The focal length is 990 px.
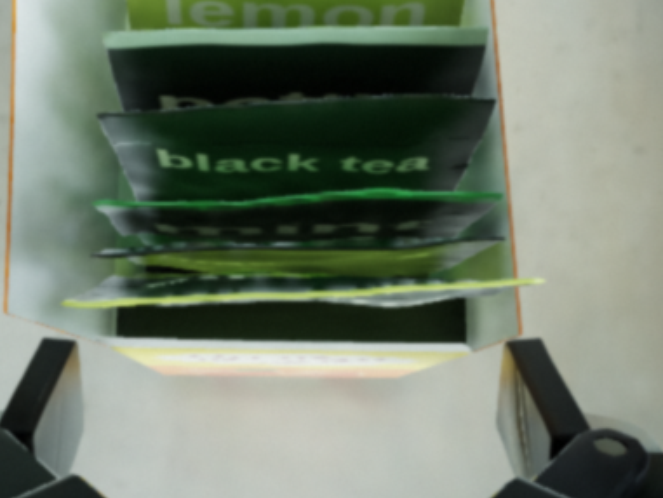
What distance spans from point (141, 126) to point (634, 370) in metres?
0.19

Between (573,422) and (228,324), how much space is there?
6.2 centimetres

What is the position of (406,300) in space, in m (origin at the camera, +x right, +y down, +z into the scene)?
(0.011, 0.007, 0.141)

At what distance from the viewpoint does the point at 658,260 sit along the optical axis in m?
0.30

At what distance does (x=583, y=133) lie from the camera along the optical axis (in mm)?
302

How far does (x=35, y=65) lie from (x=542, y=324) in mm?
181

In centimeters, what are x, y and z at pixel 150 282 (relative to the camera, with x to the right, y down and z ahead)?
(-2.8, 0.5, 15.2)

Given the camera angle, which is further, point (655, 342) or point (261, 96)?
point (655, 342)

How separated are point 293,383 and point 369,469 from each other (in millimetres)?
32

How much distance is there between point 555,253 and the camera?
0.29 meters

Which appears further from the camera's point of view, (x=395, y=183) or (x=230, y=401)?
(x=230, y=401)

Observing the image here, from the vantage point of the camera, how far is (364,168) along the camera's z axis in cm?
17.3

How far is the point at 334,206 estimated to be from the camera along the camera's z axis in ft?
0.51

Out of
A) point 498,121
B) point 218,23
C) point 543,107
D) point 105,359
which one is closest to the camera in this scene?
point 498,121

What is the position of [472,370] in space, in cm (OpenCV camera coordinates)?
(4.0, 3.5, 28.7)

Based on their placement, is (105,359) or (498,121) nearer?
(498,121)

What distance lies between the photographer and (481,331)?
171 millimetres

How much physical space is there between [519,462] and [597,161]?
0.14 m

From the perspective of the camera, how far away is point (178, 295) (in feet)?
0.43

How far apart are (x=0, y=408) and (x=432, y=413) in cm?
12.2

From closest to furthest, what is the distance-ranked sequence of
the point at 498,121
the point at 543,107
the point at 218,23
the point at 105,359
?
the point at 498,121, the point at 218,23, the point at 105,359, the point at 543,107

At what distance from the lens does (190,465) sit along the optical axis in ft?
0.91

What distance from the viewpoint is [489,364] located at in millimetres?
288
